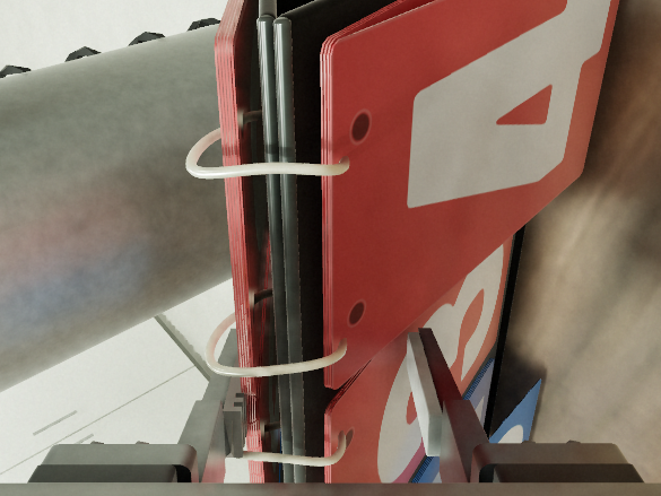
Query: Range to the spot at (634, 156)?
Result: 24.7 cm
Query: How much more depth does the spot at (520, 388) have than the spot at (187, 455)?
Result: 20.5 cm
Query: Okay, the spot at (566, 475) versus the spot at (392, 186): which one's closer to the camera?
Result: The spot at (566, 475)
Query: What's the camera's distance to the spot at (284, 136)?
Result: 13.0 cm
